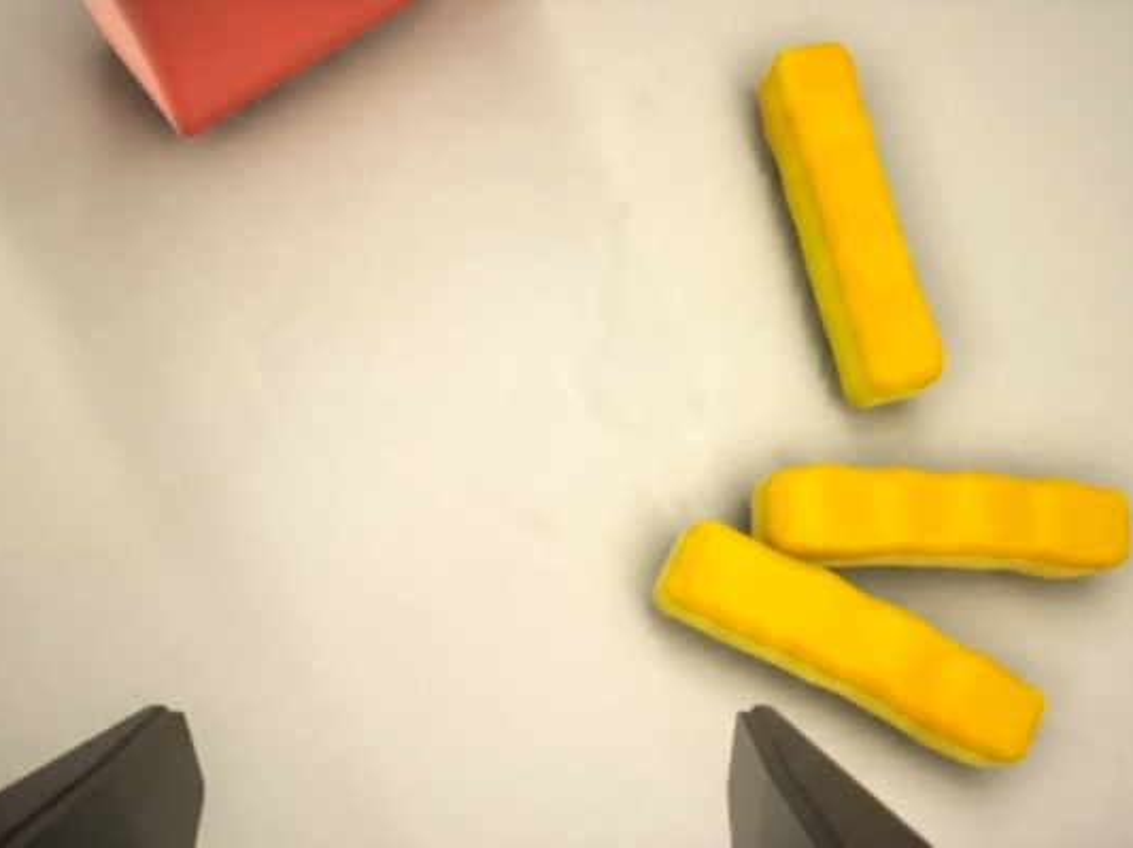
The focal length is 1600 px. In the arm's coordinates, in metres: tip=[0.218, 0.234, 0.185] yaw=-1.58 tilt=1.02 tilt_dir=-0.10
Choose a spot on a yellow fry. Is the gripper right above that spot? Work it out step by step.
Yellow fry: at (844, 200)
Where the gripper would land: (407, 763)
Gap right in the picture ≈ 0.058 m
Gap up in the picture ≈ 0.077 m
Picture right, in the arm's axes = (cos(yaw), sin(yaw)) = (cos(-1.58), sin(-1.58)) = (-0.009, -1.000)
Picture up, in the arm's axes = (-sin(yaw), cos(yaw)) = (1.000, -0.009)
Move = gap right · picture right + gap up · picture up = 0.058 · (-0.009, -1.000) + 0.077 · (1.000, -0.009) = (0.076, -0.059) m
Target = tip + move = (0.218, 0.234) + (0.076, -0.059) = (0.294, 0.175) m
Length of the move = √(0.076² + (-0.059)²) = 0.096 m
Lined up (within 0.02 m)? 0.096 ≥ 0.02, so no
